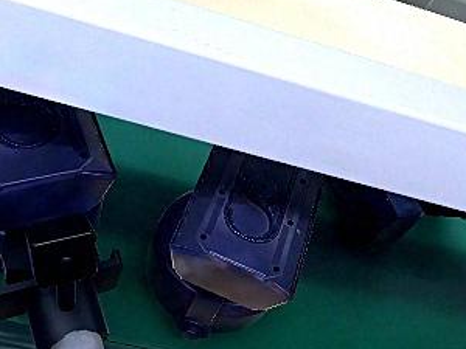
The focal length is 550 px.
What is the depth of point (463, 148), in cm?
26.7
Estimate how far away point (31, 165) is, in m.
0.393
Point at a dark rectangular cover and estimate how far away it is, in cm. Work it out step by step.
Pixel: (243, 200)
Edge pixels: (191, 202), (305, 233)
Apparent size = sqrt((305 - 191)^2 + (233 - 202)^2) = 118 px
True size: about 10.7 cm
Depth = focal length * true size / apparent size = 550 * 10.7 / 118 = 49.9 cm
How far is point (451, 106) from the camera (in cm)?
26.2
